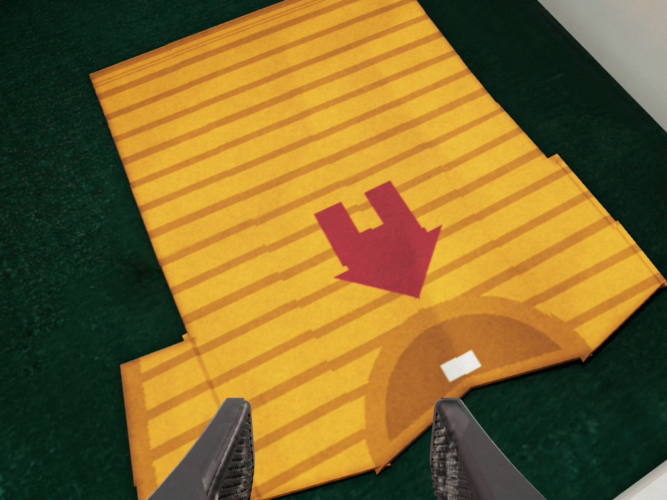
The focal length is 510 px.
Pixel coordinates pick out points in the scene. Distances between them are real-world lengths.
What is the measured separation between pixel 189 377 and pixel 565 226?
306 mm

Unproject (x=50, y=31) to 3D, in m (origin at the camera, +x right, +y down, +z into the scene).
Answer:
(-0.281, -0.217, 0.510)

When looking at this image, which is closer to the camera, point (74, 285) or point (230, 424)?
point (230, 424)

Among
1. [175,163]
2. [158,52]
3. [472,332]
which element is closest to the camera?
[472,332]

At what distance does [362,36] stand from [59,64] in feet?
0.96

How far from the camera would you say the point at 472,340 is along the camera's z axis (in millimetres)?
373

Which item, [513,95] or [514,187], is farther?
[513,95]

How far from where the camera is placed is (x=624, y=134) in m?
0.45

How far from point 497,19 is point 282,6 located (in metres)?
0.21

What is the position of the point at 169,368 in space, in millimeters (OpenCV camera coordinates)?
(-118, 85, 371)

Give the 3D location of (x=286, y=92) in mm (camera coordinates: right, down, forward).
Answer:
(-43, -143, 467)

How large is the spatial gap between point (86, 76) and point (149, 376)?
298 mm

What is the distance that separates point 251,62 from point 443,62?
178mm

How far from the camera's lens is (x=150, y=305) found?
0.40 metres

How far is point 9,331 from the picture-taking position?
0.39 metres

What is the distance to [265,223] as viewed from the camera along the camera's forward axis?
0.41m

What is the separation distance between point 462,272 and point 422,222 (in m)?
0.05

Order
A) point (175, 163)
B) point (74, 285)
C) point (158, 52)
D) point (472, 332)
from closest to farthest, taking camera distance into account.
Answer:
1. point (472, 332)
2. point (74, 285)
3. point (175, 163)
4. point (158, 52)

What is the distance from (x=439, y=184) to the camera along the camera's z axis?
16.72 inches

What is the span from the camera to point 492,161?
43.1cm

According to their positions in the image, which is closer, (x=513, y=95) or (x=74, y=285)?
(x=74, y=285)

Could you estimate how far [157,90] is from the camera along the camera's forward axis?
1.546ft

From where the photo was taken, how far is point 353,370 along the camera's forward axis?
1.204ft
